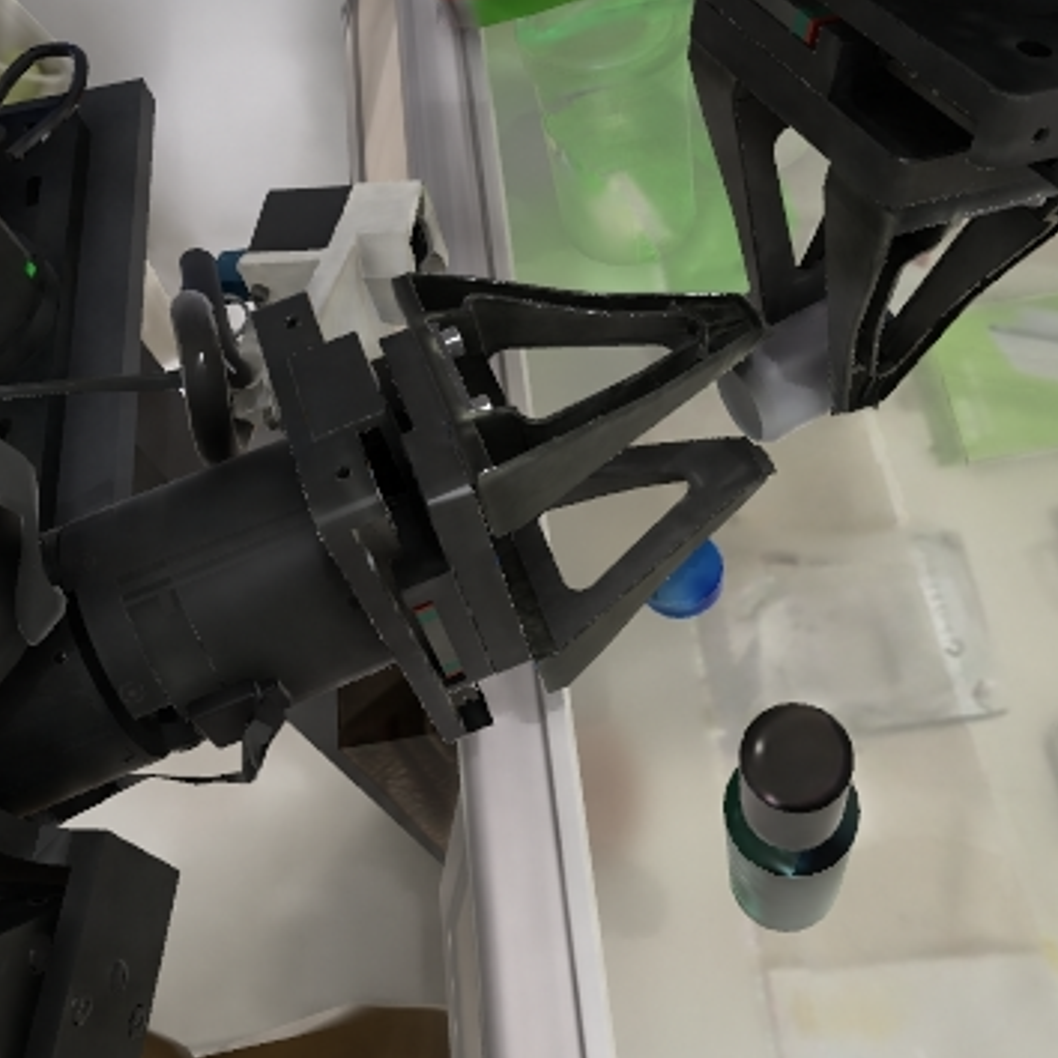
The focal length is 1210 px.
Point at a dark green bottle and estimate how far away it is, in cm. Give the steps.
Location: (802, 904)
Edge pixels: (726, 846), (848, 861)
Size in the image = √((848 - 726)² + (861 - 846)²) = 123 px
Real size ≈ 2.6 cm
Depth = focal length · real size / size in the image = 1210 · 2.6 / 123 = 25.6 cm
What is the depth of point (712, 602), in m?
0.357
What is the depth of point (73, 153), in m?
0.458
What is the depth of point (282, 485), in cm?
25.3
